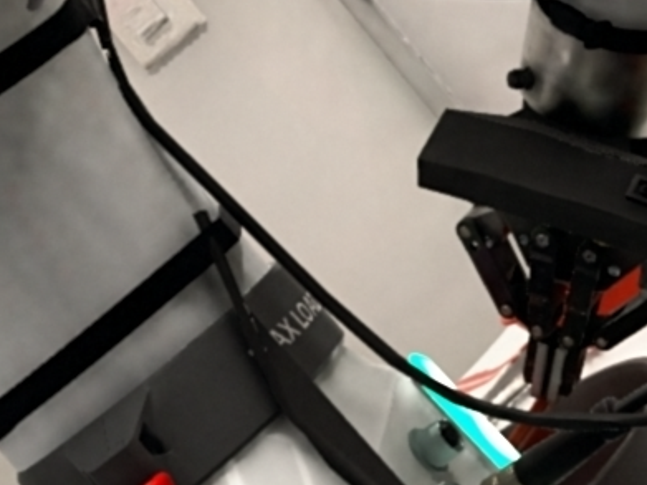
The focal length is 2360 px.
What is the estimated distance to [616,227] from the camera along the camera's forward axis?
1.080 m

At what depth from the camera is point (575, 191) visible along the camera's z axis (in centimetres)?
108.5

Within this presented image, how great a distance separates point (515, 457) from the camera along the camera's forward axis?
0.814 metres

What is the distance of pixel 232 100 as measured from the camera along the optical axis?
2.240 m

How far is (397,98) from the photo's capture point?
7.264ft

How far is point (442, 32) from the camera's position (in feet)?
7.162

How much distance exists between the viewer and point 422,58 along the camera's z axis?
219.2 centimetres

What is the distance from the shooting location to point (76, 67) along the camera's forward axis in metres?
0.775
